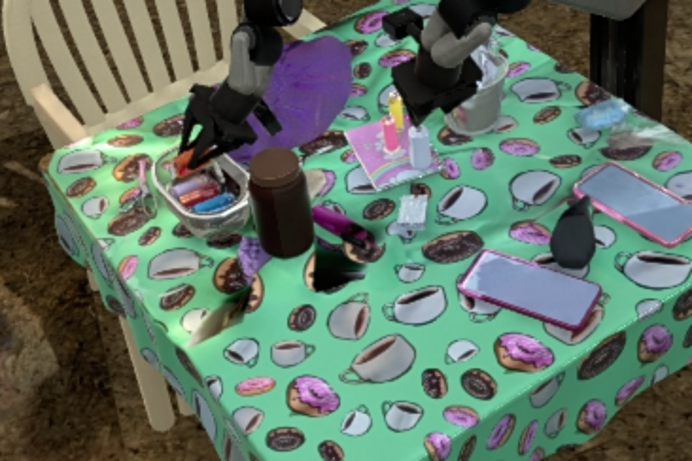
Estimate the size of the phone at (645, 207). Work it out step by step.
Actual size ≈ 16.5 cm
Endpoints: (586, 175), (691, 232)
Size in pixels = √((691 - 586)² + (232 - 175)²) = 119 px
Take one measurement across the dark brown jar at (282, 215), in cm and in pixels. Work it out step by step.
Actual size ≈ 7.7 cm
Endpoints: (253, 220), (311, 211)
Size in pixels = √((311 - 253)² + (220 - 211)²) = 59 px
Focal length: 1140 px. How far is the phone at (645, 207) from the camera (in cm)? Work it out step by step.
Depth = focal length · actual size / size in pixels = 1140 · 16.5 / 119 = 158.1 cm
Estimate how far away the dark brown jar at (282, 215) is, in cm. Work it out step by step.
Depth = focal length · actual size / size in pixels = 1140 · 7.7 / 59 = 148.8 cm
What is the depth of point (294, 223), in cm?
148.2
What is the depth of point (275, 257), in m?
1.522
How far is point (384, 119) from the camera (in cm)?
163.4
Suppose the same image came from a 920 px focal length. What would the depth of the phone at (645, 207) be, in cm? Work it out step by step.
Depth = focal length · actual size / size in pixels = 920 · 16.5 / 119 = 127.6 cm
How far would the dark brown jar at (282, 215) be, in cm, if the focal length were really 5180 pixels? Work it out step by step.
Depth = focal length · actual size / size in pixels = 5180 · 7.7 / 59 = 676.0 cm
